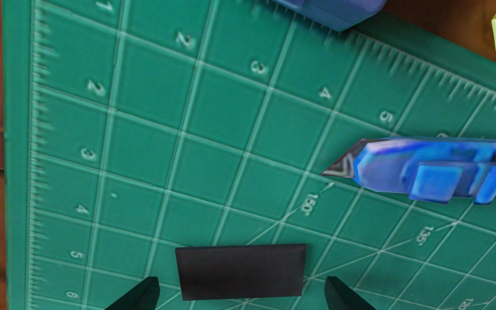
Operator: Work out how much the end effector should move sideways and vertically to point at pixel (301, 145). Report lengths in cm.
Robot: right: 2.3 cm, up: 6.0 cm
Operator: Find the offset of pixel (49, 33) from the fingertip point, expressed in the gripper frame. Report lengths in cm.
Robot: left: 6.0 cm, up: 9.8 cm, forward: 0.7 cm
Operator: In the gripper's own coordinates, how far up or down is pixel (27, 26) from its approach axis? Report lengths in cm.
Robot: up: 10.0 cm
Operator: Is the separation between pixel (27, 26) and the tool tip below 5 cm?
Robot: no
